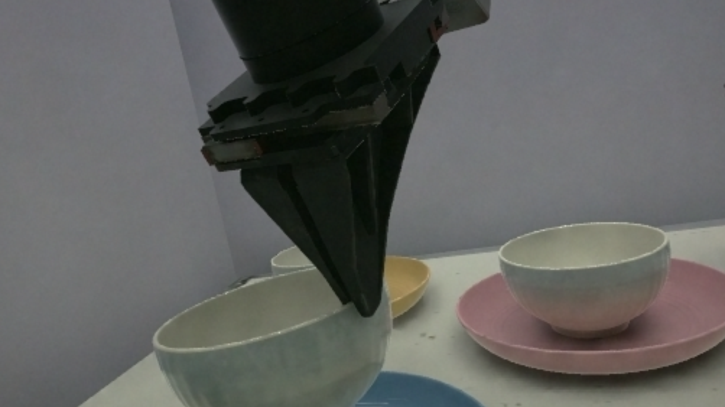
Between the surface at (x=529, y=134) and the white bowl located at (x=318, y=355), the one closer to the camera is the white bowl located at (x=318, y=355).
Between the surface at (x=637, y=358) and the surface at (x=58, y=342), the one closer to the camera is the surface at (x=637, y=358).
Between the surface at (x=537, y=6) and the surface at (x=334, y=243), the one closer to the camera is the surface at (x=334, y=243).
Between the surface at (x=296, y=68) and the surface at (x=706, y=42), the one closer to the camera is the surface at (x=296, y=68).
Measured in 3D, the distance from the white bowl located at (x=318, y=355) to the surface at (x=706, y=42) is 62.1 cm.
